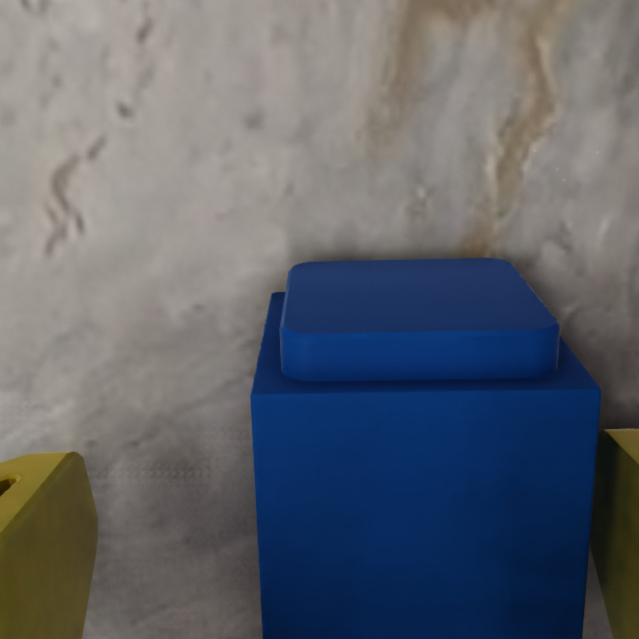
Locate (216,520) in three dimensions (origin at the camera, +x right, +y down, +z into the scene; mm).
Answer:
(-14, 28, 119)

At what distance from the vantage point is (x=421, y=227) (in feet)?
0.345

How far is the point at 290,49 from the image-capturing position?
98 mm

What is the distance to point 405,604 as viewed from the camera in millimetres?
84

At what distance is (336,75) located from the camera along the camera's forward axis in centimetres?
9.9

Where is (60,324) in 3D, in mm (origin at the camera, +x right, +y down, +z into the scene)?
(-34, 1, 110)

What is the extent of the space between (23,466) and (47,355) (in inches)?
0.99

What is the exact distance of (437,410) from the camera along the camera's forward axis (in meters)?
0.078

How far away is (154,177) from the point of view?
0.103 meters

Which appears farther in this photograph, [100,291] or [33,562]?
[100,291]

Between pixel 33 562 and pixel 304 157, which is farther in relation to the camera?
pixel 304 157

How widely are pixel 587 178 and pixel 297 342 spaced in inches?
1.82

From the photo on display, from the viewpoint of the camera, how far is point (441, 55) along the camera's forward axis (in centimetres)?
9.8

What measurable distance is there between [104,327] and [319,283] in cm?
3.3

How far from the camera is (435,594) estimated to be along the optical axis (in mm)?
84

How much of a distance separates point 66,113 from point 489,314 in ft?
0.183
